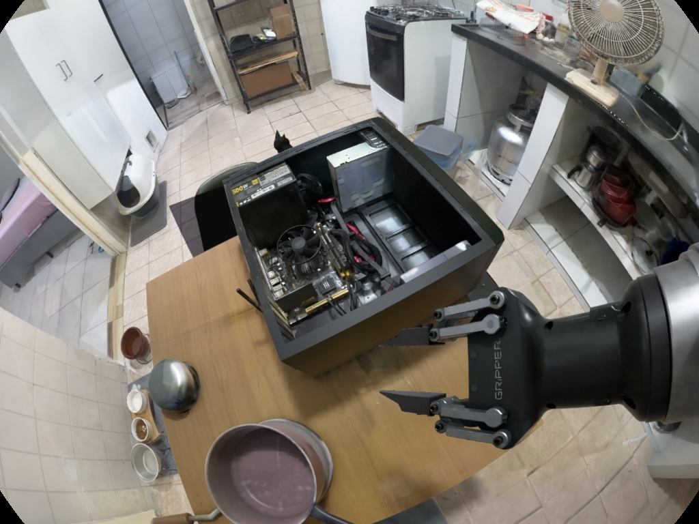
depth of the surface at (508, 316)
Approximately 138 mm
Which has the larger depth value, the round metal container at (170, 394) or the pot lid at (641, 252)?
The pot lid
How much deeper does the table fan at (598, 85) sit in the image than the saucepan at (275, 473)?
Approximately 288 mm
